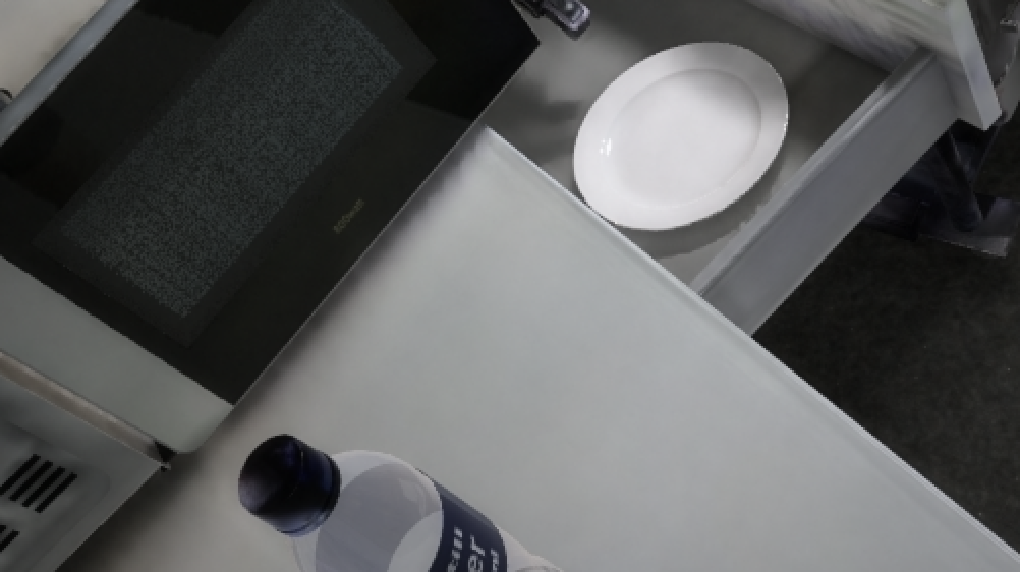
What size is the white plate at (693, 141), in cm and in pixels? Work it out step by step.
Physical span ≈ 18.9 cm
Edge pixels: (578, 187), (783, 85)
Apparent span = √((783 − 578)² + (187 − 85)²) = 229 px
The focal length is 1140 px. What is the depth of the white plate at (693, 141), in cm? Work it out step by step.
Depth = focal length × physical span / apparent span = 1140 × 18.9 / 229 = 94.1 cm
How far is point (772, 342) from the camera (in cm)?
160.4
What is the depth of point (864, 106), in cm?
81.5
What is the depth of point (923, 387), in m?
1.464
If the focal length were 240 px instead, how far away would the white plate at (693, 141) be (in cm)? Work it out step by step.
Depth = focal length × physical span / apparent span = 240 × 18.9 / 229 = 19.8 cm
